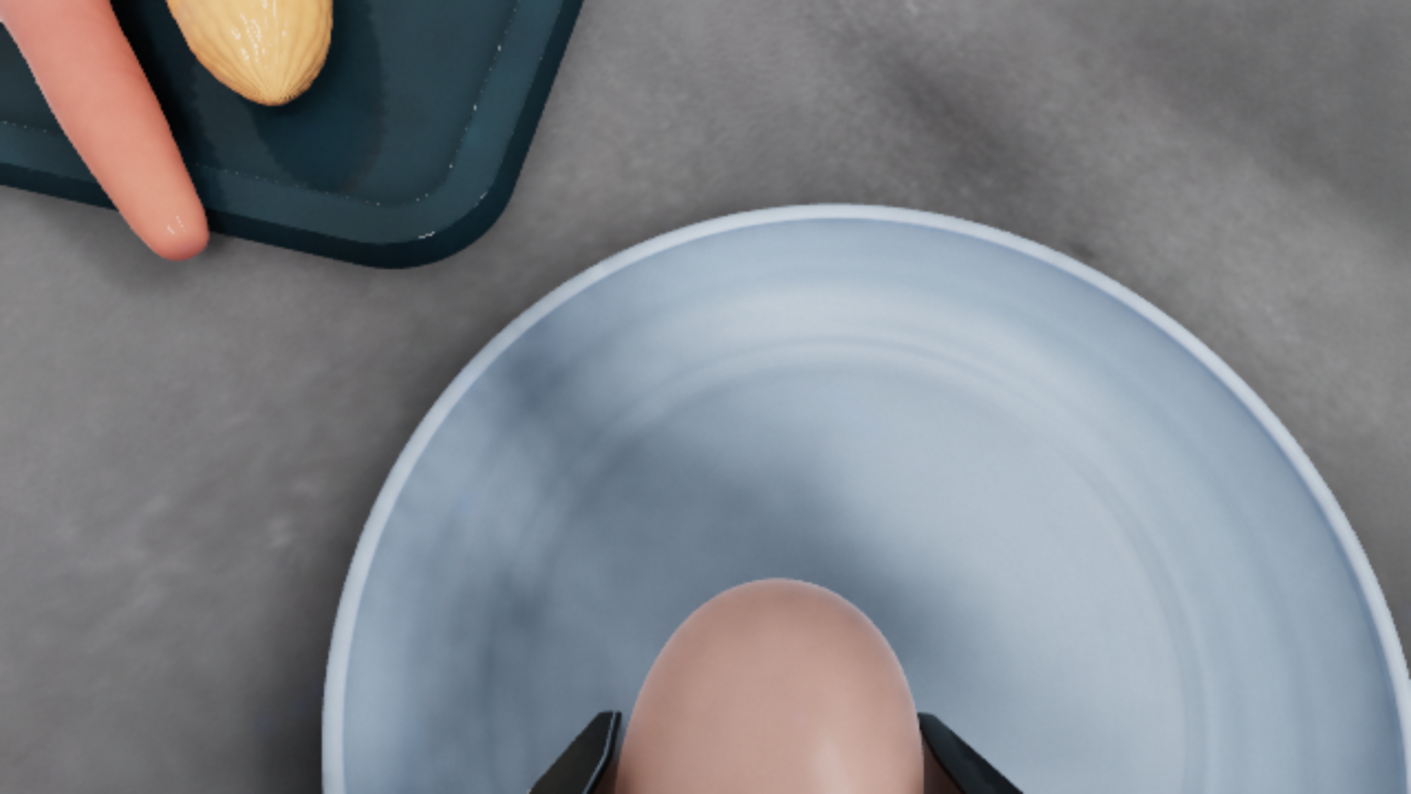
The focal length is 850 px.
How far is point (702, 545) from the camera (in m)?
0.187
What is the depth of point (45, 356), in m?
0.205
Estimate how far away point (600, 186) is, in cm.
22.3
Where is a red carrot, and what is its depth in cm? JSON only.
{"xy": [69, 67], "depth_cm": 19.3}
